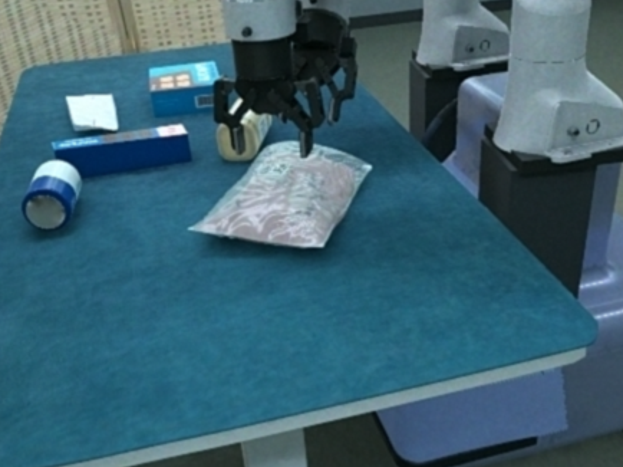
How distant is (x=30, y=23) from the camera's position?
1.897m

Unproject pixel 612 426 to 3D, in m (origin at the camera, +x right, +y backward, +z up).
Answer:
(0.600, -1.418, -0.384)

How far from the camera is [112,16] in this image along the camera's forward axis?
195.3 centimetres

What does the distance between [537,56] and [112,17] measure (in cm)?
126.4

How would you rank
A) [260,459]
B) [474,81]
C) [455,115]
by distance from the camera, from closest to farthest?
[260,459] → [474,81] → [455,115]

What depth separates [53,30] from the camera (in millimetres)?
1923

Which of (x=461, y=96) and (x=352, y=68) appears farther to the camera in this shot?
(x=461, y=96)

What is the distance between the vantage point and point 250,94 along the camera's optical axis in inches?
37.30

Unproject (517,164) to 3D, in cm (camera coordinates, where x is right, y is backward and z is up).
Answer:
(31.6, -111.6, 10.5)

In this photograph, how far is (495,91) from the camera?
1.352 meters

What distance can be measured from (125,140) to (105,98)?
1.087ft

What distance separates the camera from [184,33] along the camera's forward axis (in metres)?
2.043

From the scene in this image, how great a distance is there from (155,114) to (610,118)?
2.702ft

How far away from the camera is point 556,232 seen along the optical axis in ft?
3.873

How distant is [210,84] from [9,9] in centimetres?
75.5

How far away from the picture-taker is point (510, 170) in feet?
3.680

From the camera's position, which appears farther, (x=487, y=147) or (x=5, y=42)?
(x=5, y=42)

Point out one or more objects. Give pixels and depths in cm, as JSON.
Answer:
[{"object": "white paper bag", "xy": [94, 107], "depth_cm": 144.1}, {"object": "clear plastic bag", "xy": [313, 190], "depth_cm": 99.1}]
